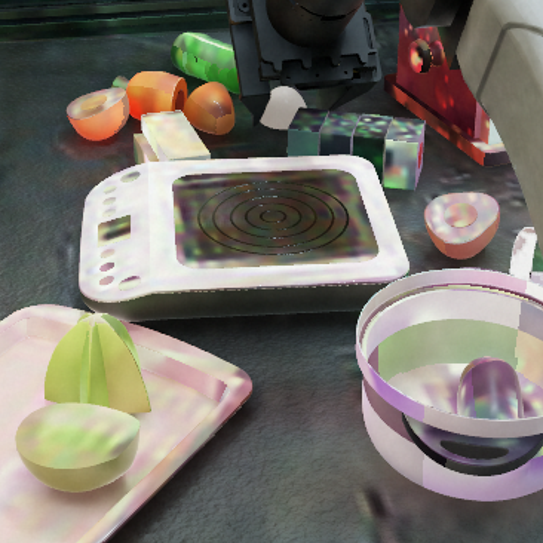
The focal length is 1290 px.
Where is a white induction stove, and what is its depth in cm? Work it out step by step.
Pixel: (171, 239)
Endpoints: (80, 244), (395, 229)
Span in the image = √((395 - 80)² + (244 - 229)²) = 315 px
Actual span ≈ 18.3 cm
Distance = focal length · actual span / span in the image = 1290 · 18.3 / 315 = 74.9 cm
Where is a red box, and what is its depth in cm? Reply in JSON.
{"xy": [493, 149], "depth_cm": 88.5}
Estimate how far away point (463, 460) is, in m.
0.541
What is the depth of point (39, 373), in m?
0.670
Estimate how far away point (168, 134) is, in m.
0.857
